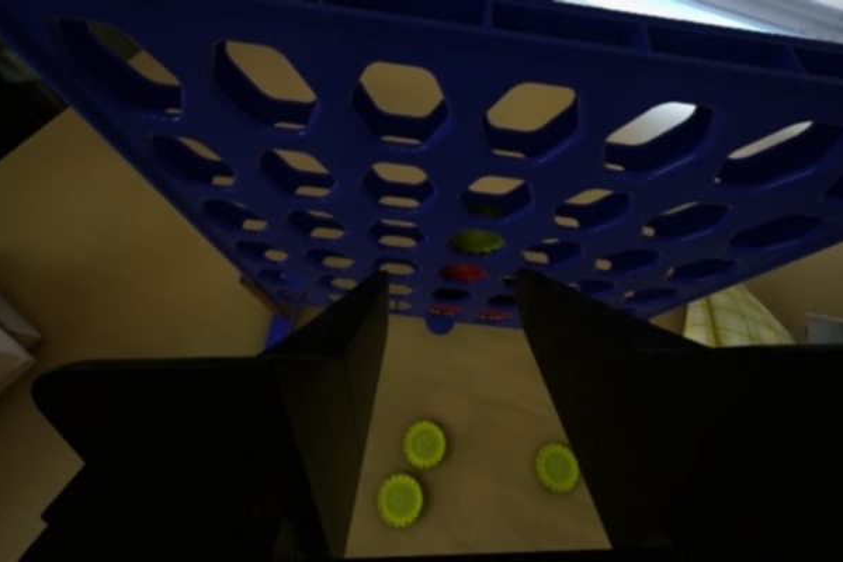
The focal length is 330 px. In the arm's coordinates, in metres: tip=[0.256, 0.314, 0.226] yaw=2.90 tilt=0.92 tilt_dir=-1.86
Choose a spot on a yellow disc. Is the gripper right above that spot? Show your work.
Yellow disc: pixel (395, 492)
Going straight down, the gripper lands at: (416, 365)
Gap right in the image ≈ -0.017 m
Gap up in the image ≈ -0.091 m
Image right, in the arm's axes = (cos(yaw), sin(yaw)) = (cos(2.90), sin(2.90)) = (-0.971, 0.239)
Image up, in the arm's axes = (-sin(yaw), cos(yaw)) = (-0.239, -0.971)
Move = gap right * image right + gap up * image up = -0.017 * (-0.971, 0.239) + (-0.091) * (-0.239, -0.971) = (0.038, 0.084) m
Target = tip + move = (0.256, 0.314) + (0.038, 0.084) = (0.294, 0.398) m
Distance to move = sqrt(0.038^2 + 0.084^2) = 0.092 m
Lined up (within 0.02 m)? 0.092 >= 0.02, so no
